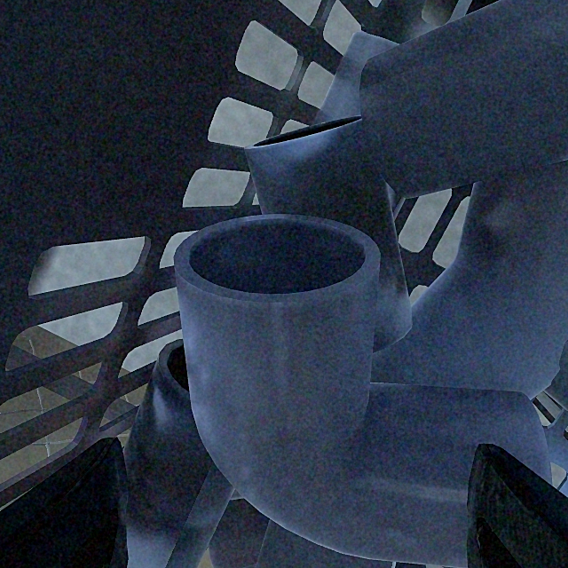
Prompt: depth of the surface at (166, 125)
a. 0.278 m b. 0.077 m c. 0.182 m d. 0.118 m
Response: d.

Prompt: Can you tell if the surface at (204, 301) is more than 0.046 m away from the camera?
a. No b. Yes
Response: b.

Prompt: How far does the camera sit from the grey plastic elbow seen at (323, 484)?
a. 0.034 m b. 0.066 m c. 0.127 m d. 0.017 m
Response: c.

